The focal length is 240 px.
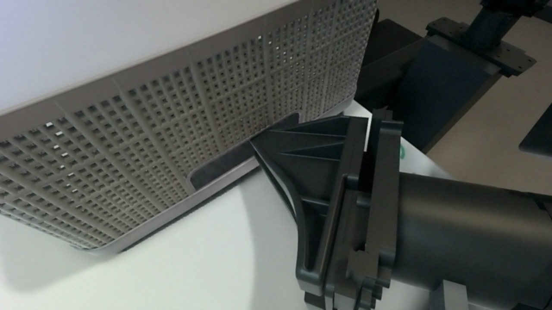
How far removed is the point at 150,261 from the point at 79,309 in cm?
4.8

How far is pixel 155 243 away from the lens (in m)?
0.184

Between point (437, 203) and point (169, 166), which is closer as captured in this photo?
point (437, 203)

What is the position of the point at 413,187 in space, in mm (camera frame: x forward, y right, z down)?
(113, 65, 15)

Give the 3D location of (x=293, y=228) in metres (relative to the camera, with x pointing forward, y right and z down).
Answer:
(0.194, 0.015, 0.060)

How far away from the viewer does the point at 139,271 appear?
0.567ft

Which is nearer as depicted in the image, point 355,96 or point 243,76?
point 243,76

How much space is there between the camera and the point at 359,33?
0.173 metres

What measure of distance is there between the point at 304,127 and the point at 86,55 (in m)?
0.122

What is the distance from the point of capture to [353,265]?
0.283 ft

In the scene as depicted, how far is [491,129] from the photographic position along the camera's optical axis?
1.303 metres

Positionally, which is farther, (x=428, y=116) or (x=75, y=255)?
(x=428, y=116)

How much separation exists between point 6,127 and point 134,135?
0.136 feet

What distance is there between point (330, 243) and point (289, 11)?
0.113 meters

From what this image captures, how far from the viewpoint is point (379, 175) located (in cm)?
11.0

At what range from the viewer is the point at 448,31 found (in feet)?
1.647

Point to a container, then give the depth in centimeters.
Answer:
[109,42], 10.7 centimeters

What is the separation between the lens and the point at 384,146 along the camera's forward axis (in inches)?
4.74
